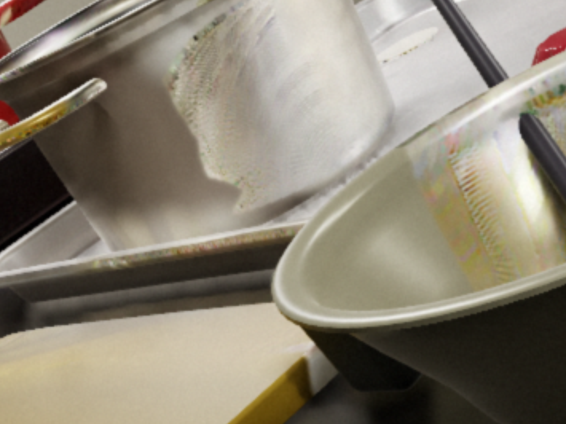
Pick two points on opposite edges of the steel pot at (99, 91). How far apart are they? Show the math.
Actual size ~ 16.8 cm
Opposite edges: (59, 178), (358, 15)
Size in the image = sqrt((358 - 59)**2 + (178 - 15)**2) = 341 px
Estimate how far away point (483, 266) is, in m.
0.419
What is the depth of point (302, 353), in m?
0.477
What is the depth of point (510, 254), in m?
0.423
